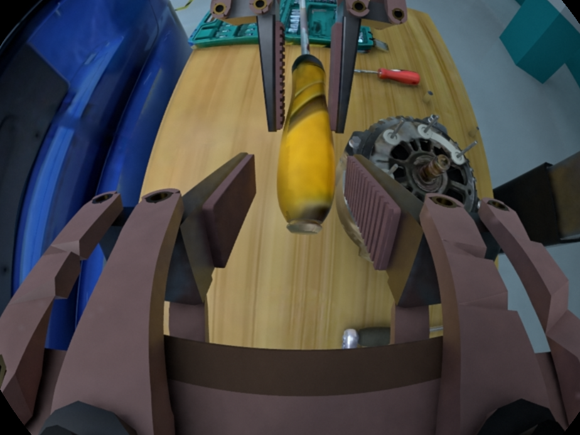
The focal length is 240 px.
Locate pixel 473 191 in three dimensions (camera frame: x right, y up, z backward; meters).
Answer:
(0.172, 0.025, -0.175)

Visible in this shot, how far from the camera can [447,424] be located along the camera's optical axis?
1.0 cm

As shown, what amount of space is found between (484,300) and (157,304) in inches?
1.44

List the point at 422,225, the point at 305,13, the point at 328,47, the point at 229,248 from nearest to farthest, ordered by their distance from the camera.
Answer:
1. the point at 422,225
2. the point at 229,248
3. the point at 305,13
4. the point at 328,47

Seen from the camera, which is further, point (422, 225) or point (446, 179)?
point (446, 179)

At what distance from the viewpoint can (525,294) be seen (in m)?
0.96

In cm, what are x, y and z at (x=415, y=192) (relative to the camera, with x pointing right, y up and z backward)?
(10.4, 2.1, -17.6)

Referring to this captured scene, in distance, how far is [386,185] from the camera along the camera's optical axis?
6.5 centimetres

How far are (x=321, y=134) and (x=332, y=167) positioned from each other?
1.7 centimetres

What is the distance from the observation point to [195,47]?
0.39 metres

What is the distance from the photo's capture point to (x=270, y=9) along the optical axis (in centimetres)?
7.6

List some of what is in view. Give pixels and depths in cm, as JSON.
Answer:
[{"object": "red handled screwdriver", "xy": [407, 77], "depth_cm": 33.6}, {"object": "yellow handled screwdriver", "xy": [309, 168], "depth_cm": 10.1}]

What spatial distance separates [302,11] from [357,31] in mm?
126

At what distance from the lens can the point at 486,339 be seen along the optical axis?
0.047ft

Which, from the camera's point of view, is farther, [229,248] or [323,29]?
[323,29]

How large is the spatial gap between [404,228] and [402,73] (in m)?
0.42

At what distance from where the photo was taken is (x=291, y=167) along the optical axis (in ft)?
0.34

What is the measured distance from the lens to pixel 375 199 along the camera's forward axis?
6.3cm
